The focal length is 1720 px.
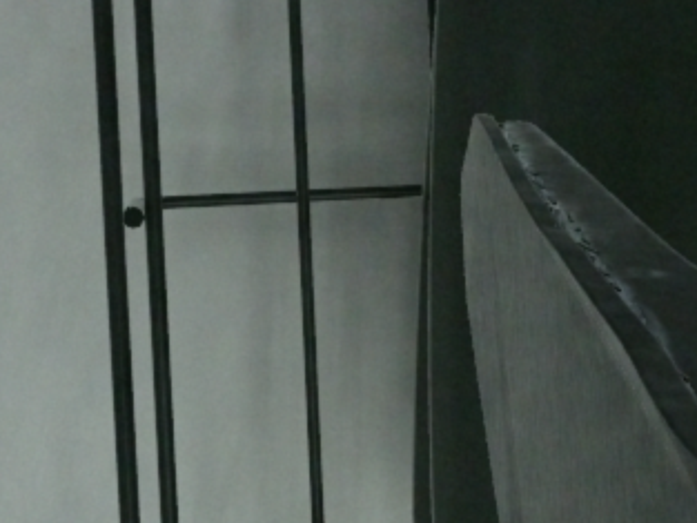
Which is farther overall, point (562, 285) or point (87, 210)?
point (87, 210)

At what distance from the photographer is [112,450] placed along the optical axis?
0.34m

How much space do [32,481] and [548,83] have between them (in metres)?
0.13

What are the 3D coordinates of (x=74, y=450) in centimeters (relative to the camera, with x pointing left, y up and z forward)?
(5.5, -3.8, 34.1)

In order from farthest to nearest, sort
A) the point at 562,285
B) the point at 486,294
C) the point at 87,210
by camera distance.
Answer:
the point at 87,210, the point at 486,294, the point at 562,285

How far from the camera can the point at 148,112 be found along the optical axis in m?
0.23

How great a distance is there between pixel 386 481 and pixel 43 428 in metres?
0.07

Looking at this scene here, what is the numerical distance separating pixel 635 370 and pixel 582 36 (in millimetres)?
199

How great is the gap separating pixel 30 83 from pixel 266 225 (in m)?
0.05

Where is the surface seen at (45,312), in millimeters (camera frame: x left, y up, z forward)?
(60, -10, 339)

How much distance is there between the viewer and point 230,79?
13.47 inches

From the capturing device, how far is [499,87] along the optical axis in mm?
291

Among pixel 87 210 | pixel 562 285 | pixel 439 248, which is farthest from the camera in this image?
pixel 87 210

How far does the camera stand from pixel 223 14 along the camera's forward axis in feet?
1.12

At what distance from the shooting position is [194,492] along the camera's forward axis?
0.34 metres

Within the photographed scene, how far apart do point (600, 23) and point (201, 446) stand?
0.12 meters

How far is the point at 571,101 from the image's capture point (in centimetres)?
28.7

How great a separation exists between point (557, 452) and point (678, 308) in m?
0.02

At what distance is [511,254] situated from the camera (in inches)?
5.17

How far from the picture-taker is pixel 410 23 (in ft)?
1.14

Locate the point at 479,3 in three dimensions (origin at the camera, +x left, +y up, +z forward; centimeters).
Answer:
(-2.2, 4.4, 29.3)
